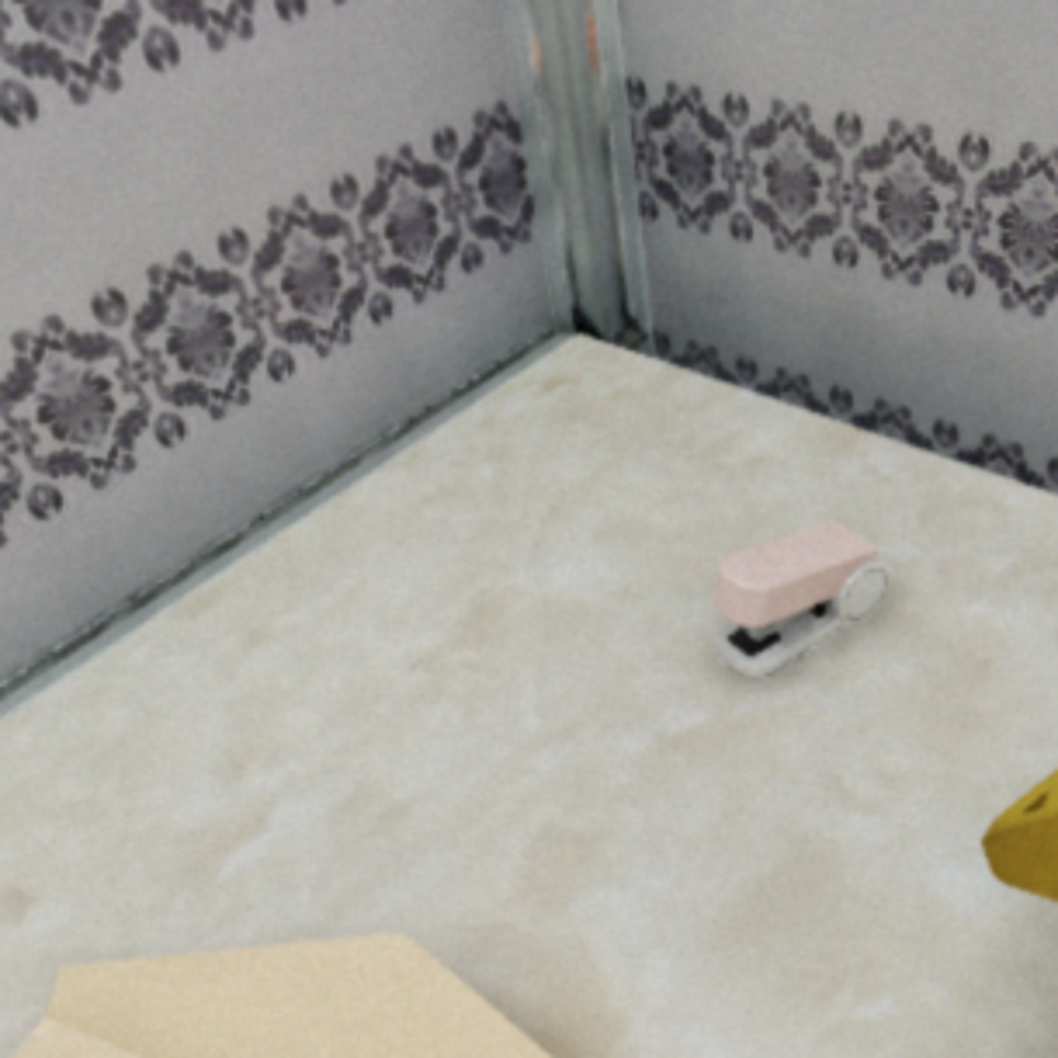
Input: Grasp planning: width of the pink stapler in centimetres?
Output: 4.4 cm
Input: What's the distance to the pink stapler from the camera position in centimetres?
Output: 38.9 cm
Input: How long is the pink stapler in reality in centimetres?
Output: 6.4 cm
